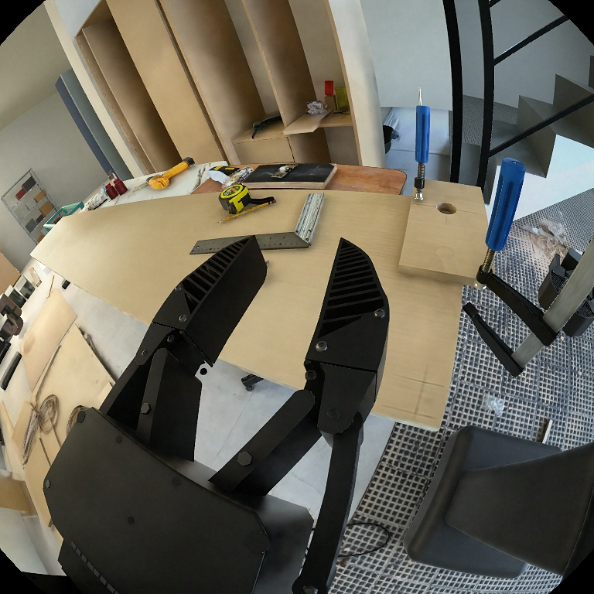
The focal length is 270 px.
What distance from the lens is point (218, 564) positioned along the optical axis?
0.033 m

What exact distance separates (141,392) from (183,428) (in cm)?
2.5

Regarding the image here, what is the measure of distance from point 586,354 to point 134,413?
5.708 ft

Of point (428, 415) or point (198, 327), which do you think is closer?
point (198, 327)

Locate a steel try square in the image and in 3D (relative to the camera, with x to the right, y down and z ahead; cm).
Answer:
[303,236], at (1.1, -10.2, 44.5)

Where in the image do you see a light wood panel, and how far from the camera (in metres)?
(87, 394), 1.306 metres

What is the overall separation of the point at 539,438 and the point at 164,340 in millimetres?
1359

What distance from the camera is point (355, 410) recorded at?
65 millimetres

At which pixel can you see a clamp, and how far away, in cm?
(424,117), 32.7 cm

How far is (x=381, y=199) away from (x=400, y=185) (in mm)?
120

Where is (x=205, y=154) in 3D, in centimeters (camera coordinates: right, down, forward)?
(-61.5, -95.7, 155.2)

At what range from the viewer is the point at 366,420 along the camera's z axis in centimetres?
95.7

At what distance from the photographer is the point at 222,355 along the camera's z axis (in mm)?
348

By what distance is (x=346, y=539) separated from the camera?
0.682 metres

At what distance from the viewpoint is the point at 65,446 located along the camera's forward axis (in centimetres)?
5.6

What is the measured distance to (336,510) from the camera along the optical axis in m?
0.050

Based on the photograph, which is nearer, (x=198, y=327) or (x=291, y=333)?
(x=198, y=327)

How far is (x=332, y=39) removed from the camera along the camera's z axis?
1.016 meters

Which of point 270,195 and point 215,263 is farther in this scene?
point 270,195

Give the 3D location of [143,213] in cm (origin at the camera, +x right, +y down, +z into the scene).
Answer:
(-51.2, -27.7, 76.5)

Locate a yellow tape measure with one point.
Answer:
(240, 196)

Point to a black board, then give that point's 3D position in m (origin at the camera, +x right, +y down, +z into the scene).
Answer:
[322,178], at (0.061, -0.279, 0.586)
